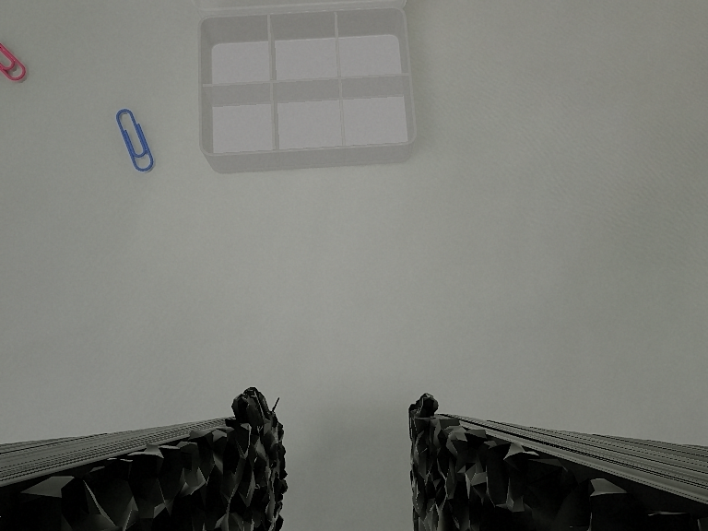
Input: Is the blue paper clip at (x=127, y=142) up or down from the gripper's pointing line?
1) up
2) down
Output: 1)
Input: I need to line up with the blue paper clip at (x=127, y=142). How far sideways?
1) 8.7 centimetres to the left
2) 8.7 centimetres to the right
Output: 1)
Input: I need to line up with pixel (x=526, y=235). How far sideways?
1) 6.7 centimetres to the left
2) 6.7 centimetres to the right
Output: 2)
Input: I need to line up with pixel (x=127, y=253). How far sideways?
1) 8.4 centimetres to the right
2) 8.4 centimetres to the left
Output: 2)
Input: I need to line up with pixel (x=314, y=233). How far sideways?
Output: 1.4 centimetres to the left
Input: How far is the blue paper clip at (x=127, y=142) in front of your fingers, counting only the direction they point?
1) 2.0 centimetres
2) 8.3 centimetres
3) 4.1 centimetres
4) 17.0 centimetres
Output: 4)
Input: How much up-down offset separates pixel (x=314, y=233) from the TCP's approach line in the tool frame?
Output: 0.8 centimetres up
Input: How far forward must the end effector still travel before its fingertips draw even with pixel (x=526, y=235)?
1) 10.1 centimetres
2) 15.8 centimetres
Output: 2)
